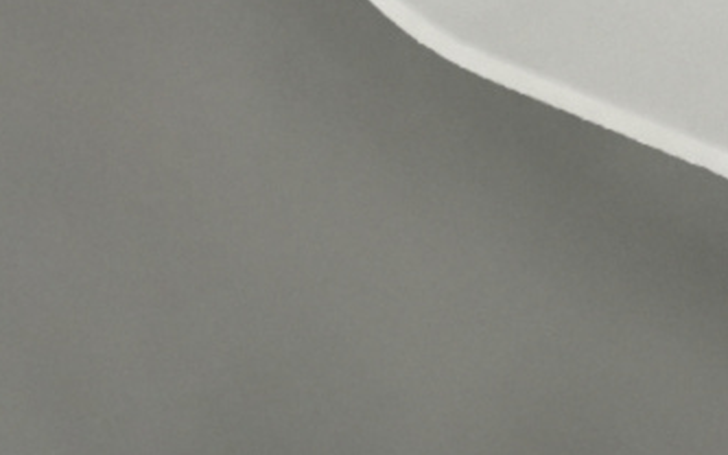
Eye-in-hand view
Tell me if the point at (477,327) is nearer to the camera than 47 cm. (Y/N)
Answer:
Y.
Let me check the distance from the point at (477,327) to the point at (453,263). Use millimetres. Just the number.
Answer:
17
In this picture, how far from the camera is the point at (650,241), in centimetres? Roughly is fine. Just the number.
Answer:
24
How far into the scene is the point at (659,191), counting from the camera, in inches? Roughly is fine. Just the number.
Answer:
9
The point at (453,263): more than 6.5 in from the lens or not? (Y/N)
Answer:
Y.
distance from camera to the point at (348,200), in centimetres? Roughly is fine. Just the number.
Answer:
28
